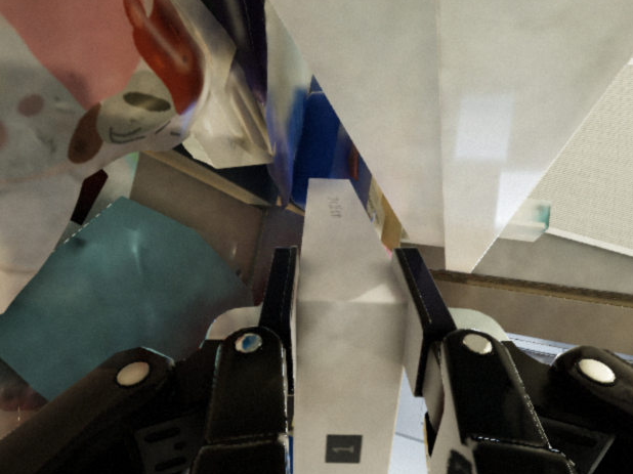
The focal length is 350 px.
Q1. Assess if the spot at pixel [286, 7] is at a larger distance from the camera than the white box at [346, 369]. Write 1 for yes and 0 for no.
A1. 1

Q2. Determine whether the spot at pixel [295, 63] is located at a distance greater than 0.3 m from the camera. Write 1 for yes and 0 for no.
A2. 0

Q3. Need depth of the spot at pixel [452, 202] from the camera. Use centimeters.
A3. Approx. 19.4 cm

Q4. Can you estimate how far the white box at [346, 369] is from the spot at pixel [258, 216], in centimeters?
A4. Approx. 20.2 cm

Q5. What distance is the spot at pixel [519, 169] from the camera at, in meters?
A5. Approx. 0.135 m

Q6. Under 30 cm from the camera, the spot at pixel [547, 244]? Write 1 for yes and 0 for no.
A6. 0

